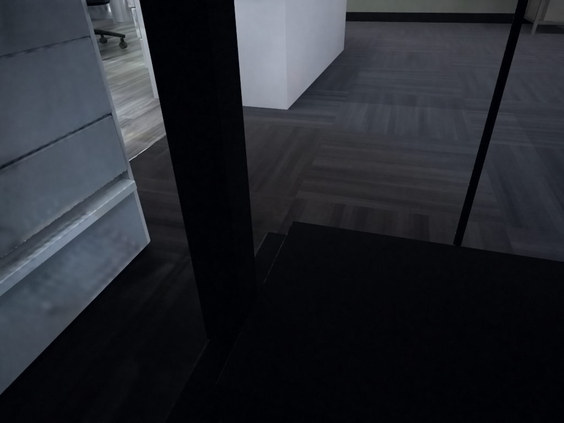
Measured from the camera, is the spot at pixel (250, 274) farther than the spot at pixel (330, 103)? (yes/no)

no

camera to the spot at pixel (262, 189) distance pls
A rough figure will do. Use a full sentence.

The estimated depth of the spot at pixel (262, 189) from the camera is 4 ft.

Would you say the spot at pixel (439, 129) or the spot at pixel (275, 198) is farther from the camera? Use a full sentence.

Seen from the camera, of the spot at pixel (439, 129) and the spot at pixel (275, 198) the further one is the spot at pixel (439, 129).

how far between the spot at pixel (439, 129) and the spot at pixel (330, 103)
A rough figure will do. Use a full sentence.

Measured in 3D, the distance from the spot at pixel (439, 129) to the spot at pixel (330, 103) is 2 ft.

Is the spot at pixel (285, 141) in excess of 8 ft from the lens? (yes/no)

no

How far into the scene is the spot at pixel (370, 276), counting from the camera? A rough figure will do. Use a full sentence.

From where the picture was taken, the spot at pixel (370, 276) is about 2 ft away.

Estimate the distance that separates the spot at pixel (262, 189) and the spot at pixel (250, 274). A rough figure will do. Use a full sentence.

From the spot at pixel (262, 189) to the spot at pixel (250, 274) it is 2 ft.

